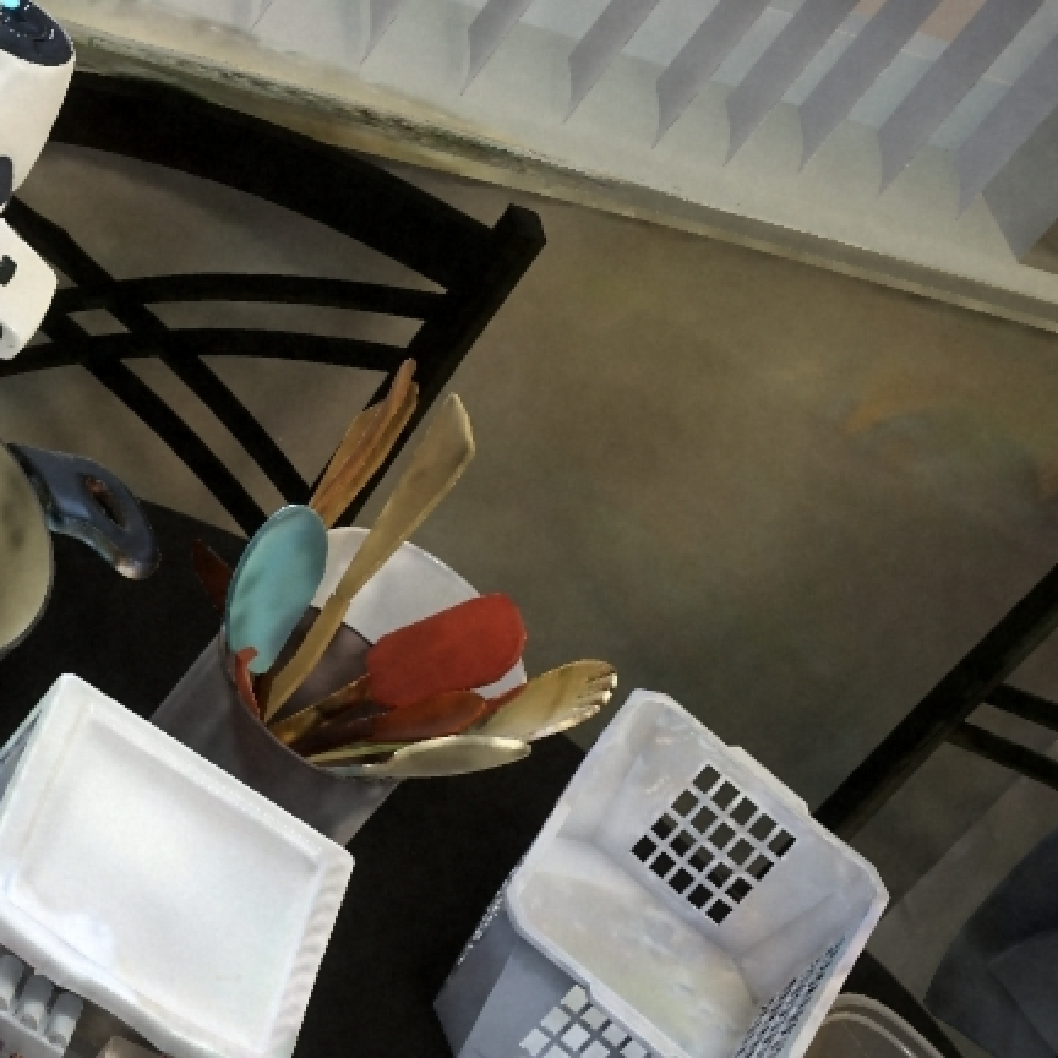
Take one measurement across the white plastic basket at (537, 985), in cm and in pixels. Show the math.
True span ≈ 19.6 cm
Edges: (524, 852), (812, 1038)
Apparent span = √((812 - 524)² + (1038 - 852)²) = 343 px
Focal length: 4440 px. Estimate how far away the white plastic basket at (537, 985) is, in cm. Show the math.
Distance = focal length × true span / apparent span = 4440 × 19.6 / 343 = 253.7 cm
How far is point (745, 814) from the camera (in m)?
3.67
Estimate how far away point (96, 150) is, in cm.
290.6
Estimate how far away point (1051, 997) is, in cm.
328.2
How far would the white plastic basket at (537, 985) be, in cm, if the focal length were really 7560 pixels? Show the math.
Distance = focal length × true span / apparent span = 7560 × 19.6 / 343 = 432.0 cm
